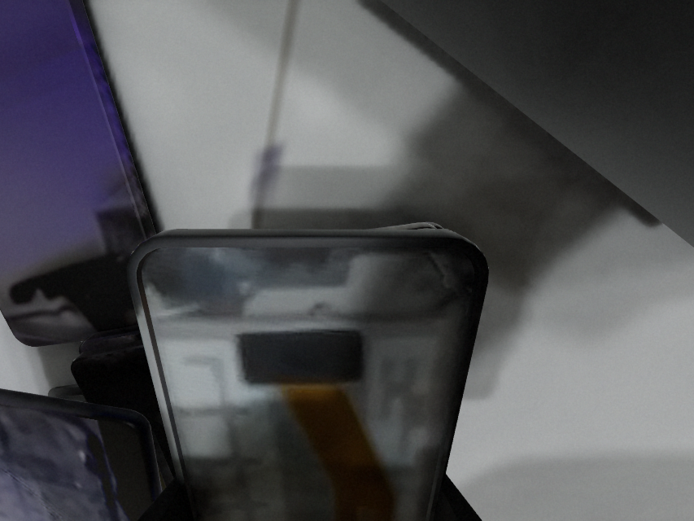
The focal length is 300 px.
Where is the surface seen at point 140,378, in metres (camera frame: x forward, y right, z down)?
(0.120, -0.087, 0.050)

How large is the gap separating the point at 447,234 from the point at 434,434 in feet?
0.183

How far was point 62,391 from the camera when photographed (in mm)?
145

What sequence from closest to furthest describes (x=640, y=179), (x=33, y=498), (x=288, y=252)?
(x=288, y=252) → (x=640, y=179) → (x=33, y=498)

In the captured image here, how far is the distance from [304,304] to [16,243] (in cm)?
12.7

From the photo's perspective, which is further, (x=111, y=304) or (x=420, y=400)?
(x=111, y=304)

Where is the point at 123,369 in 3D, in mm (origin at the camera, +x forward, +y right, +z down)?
(118, -93, 45)

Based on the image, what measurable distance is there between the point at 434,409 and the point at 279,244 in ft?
0.191

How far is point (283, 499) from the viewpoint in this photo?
0.089 meters

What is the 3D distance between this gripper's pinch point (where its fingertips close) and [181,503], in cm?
3.9

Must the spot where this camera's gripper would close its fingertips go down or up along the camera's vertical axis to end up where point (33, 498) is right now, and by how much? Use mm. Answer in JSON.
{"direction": "down", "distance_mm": 22}

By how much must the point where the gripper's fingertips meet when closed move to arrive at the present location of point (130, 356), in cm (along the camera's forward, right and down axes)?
(1.8, -7.6, -3.2)

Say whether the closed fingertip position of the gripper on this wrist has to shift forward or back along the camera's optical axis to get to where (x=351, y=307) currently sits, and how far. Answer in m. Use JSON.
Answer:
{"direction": "back", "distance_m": 0.031}

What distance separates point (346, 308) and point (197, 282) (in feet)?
0.107

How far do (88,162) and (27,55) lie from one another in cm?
3.4

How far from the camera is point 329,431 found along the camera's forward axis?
0.264 feet

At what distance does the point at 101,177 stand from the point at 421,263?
0.114 m

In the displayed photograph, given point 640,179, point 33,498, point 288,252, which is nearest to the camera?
point 288,252

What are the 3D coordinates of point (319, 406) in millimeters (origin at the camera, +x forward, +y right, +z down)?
(77, -7, 37)

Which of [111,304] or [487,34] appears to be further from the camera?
[111,304]

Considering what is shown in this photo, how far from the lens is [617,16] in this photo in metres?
0.044

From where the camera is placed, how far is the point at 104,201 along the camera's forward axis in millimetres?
105

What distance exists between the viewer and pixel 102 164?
0.101m

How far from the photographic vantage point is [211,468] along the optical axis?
0.271ft

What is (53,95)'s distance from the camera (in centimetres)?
9.3

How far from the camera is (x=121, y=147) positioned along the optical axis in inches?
3.98
